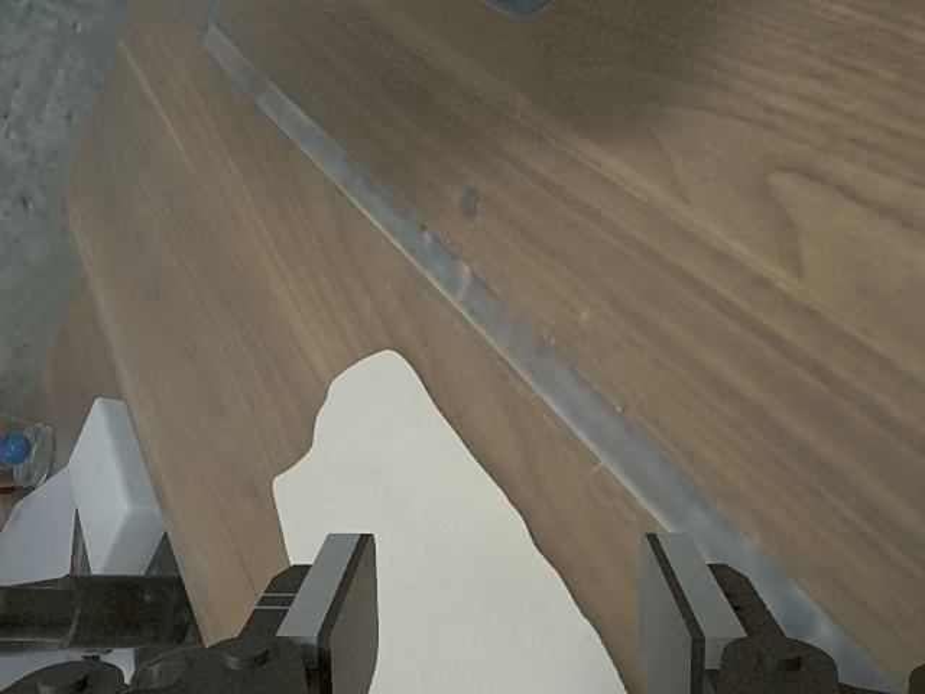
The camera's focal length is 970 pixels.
For a straight-on approach to the spot at pixel (x=862, y=357), shift the end effector 4.0in to the right and 0.5in up.
Relative to my fingers, the spot at pixel (x=882, y=528) is on my right.
The distance from the fingertips to the spot at pixel (x=917, y=498) is 6.1in.
The forward offset of the spot at pixel (x=882, y=528) from the gripper's fingertips along the gripper's axis is 4.4in.
Projected onto the approach axis, the distance from the fingertips to the spot at pixel (x=862, y=357) comes to 5.3in.
